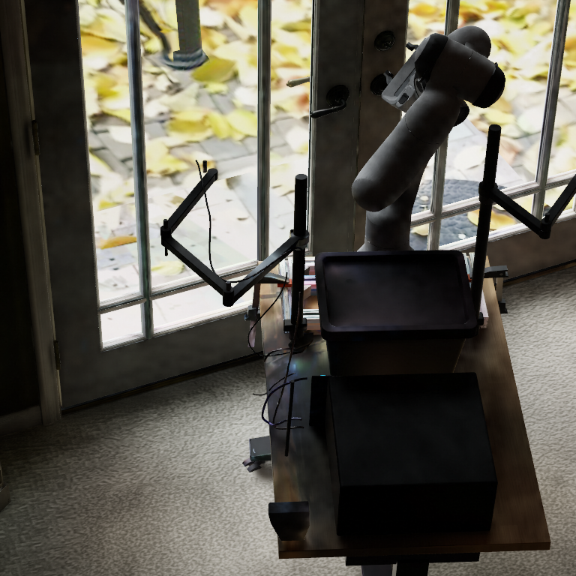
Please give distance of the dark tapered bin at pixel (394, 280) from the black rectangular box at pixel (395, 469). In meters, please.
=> 0.54 m.
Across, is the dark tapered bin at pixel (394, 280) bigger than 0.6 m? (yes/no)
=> No.
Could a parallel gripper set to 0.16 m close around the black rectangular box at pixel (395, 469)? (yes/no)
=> No.
